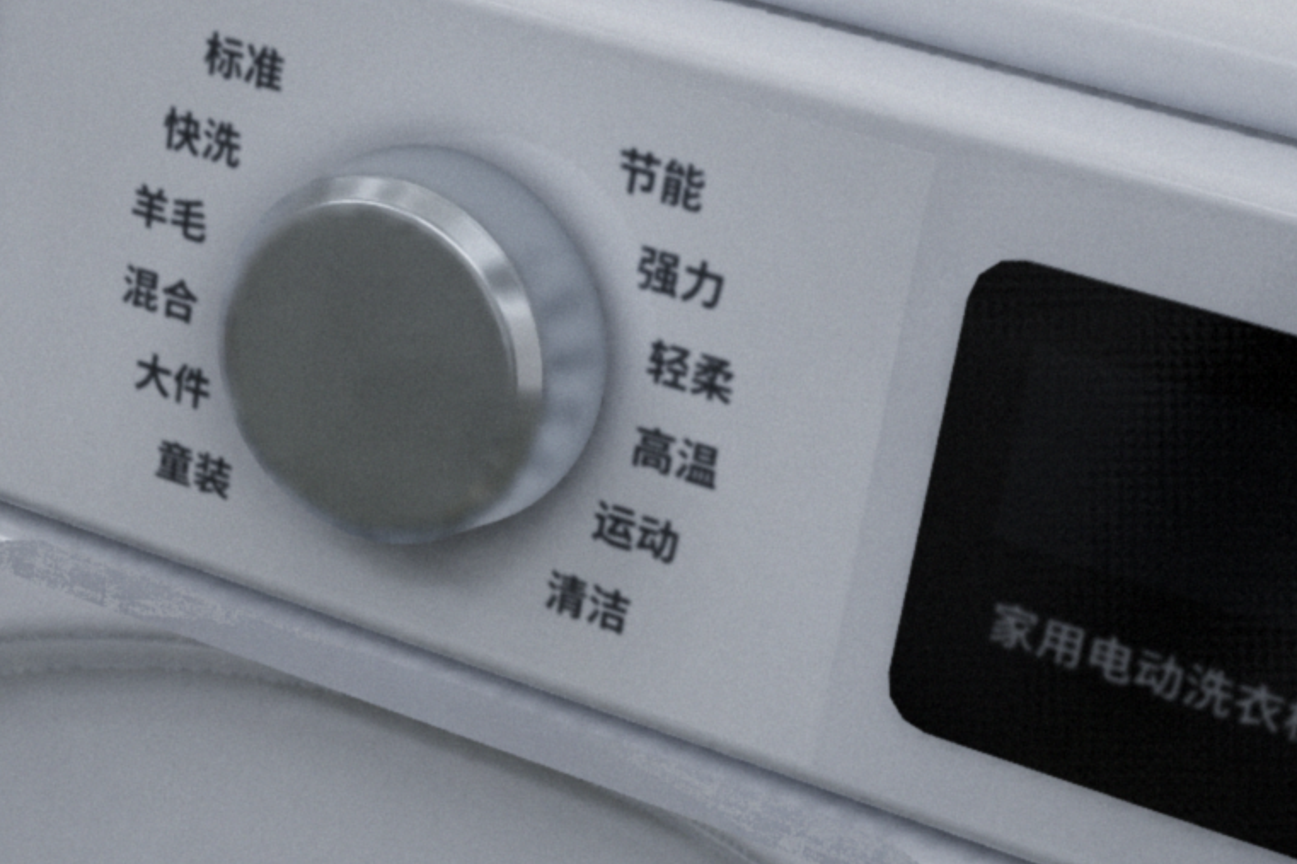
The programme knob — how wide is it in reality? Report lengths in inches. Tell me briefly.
About 2.6 inches across.
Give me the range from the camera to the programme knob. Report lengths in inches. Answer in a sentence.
The programme knob sits about 22.7 inches away.
